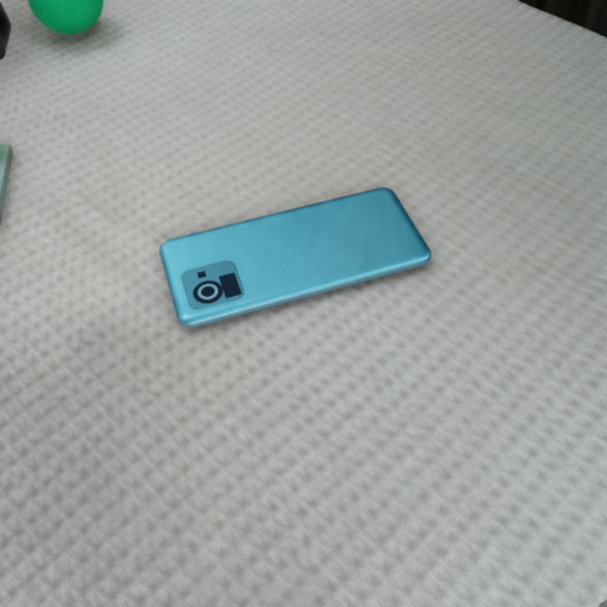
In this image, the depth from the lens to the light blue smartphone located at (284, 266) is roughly 43 centimeters.
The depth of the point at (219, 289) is 42 centimeters.
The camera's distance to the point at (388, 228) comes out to 45 centimeters.
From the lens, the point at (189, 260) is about 44 centimeters away.
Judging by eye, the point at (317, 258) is 43 centimeters from the camera.
